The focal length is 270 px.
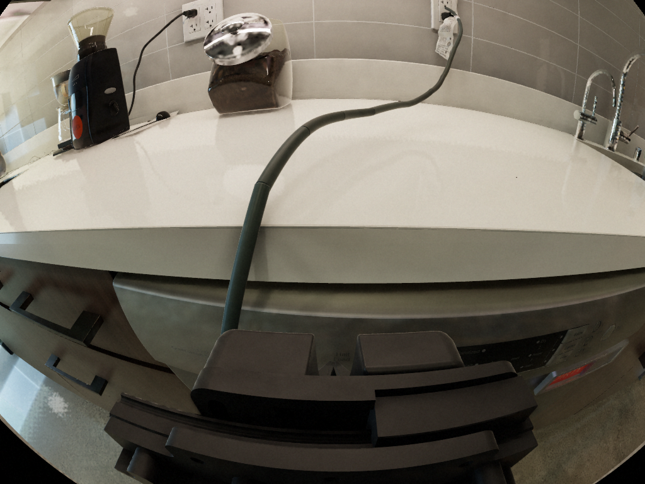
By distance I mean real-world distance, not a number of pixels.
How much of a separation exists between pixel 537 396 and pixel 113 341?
22.54 inches

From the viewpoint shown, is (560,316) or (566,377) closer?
(560,316)

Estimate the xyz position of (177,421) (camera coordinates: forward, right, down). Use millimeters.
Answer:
(37, -26, 33)

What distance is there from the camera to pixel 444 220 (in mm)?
127

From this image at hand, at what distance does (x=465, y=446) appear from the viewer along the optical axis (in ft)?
0.087

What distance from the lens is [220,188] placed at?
166 millimetres

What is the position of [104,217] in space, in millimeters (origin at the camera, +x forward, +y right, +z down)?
(145, -151, -17)

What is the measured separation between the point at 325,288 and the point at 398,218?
2.43 inches

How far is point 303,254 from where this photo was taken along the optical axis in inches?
5.38

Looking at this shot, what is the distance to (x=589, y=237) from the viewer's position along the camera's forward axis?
11.8 centimetres

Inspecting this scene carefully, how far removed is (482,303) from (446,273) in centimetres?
3.6

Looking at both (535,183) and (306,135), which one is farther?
(535,183)

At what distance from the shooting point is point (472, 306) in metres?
0.144

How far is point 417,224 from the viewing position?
4.91 inches

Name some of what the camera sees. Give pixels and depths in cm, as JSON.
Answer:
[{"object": "black coffee grinder", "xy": [87, 81], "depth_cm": 36.5}, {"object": "jar lid", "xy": [257, 33], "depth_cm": 36.1}, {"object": "cord", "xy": [276, 168], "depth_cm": 12.8}]

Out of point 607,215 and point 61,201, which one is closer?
point 607,215

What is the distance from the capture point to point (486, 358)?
0.154 metres

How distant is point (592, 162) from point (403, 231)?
18.25 inches
